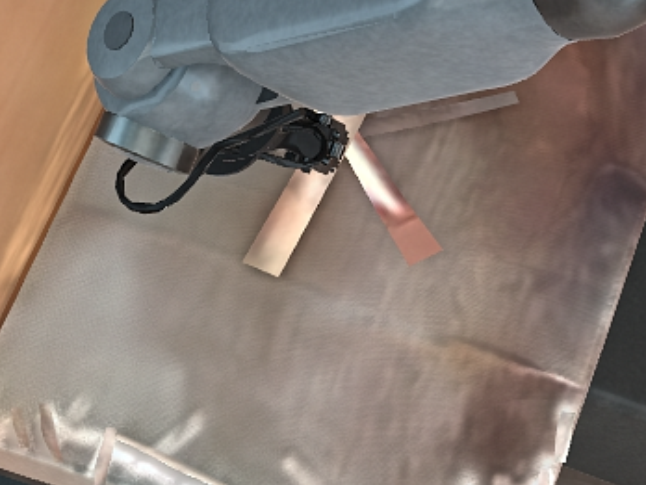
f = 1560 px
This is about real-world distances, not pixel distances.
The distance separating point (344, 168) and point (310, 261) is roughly 9 cm.
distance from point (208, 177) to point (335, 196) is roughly 10 cm
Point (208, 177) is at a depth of 121 cm.
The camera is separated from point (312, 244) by 117 cm.
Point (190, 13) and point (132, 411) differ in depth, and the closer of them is point (190, 13).
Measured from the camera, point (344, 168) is 121 cm away.
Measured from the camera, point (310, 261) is 117 cm away.
